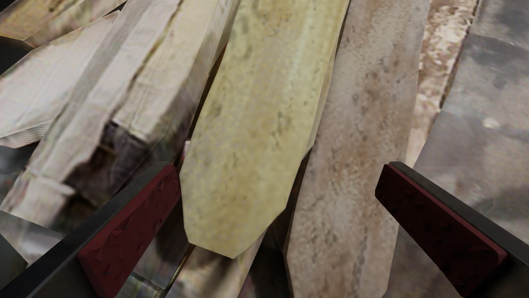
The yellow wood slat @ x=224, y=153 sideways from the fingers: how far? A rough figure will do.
left 3 cm
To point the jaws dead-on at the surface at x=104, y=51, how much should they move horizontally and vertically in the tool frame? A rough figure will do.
left 17 cm, then up 6 cm
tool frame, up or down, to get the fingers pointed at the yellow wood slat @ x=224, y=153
down
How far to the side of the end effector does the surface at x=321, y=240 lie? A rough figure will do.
right 4 cm
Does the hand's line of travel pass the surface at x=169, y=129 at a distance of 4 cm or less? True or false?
false
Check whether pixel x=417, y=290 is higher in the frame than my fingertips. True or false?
false
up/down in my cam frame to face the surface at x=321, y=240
down
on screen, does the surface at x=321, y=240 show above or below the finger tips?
below
